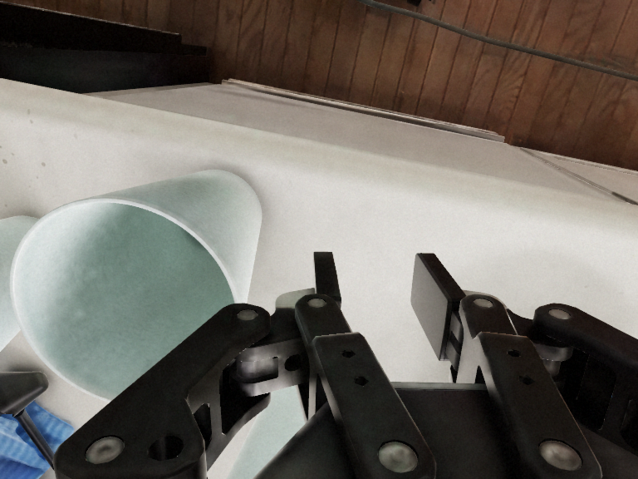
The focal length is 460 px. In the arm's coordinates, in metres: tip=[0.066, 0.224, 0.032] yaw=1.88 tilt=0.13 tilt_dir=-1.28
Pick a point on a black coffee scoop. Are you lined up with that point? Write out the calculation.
Black coffee scoop: pixel (21, 384)
Spot straight below the gripper: (365, 194)
Error right in the picture ≈ -0.238 m
Error up in the picture ≈ -0.148 m
Picture right, in the arm's axes = (cos(yaw), sin(yaw)) = (cos(1.88), sin(1.88)) = (-0.304, 0.953)
Picture up, in the arm's axes = (-sin(yaw), cos(yaw)) = (-0.953, -0.304)
Move = error right × picture right + error up × picture up = -0.238 × (-0.304, 0.953) + (-0.148) × (-0.953, -0.304) = (0.213, -0.182) m
Goal = tip + move = (0.066, 0.224) + (0.213, -0.182) = (0.279, 0.042) m
Distance to move = √(0.213² + (-0.182)²) = 0.280 m
Lined up (within 0.02 m)? 0.280 ≥ 0.02, so no
